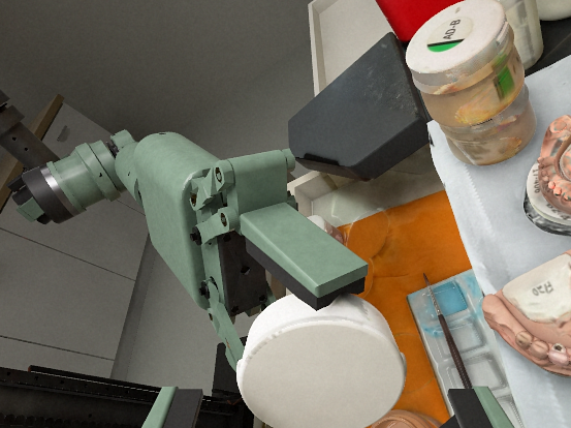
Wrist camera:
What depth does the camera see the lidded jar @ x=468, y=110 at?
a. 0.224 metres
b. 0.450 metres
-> a
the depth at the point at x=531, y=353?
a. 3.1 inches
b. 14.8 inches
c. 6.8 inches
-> c
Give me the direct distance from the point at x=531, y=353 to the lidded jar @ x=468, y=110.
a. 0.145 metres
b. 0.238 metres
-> a
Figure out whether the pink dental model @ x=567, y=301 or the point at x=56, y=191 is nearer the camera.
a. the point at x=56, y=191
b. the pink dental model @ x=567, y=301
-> b
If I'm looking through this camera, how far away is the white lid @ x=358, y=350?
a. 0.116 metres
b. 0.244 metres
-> a
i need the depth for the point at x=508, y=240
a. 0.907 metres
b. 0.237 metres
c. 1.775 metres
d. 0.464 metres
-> b
